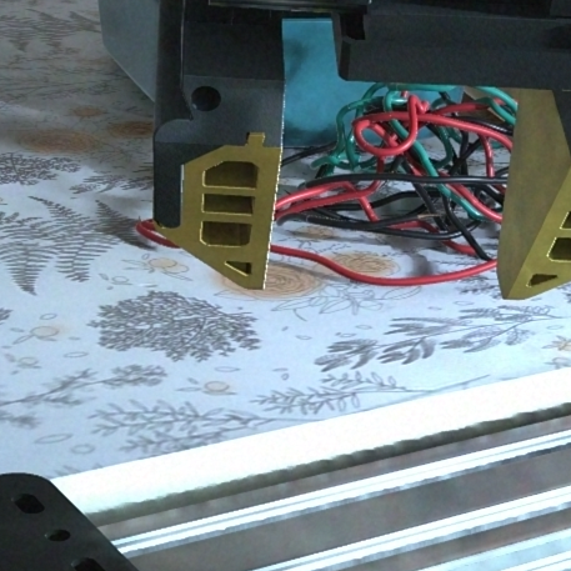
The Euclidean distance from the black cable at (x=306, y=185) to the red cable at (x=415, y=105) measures 2.1 inches.
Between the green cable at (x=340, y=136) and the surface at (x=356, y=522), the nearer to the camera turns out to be the surface at (x=356, y=522).
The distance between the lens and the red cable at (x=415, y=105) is 27.1 inches.
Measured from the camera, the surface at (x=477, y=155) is 32.5 inches away.
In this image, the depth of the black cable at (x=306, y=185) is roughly 26.9 inches.
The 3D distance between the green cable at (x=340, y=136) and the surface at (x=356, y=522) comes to 10.4 inches.
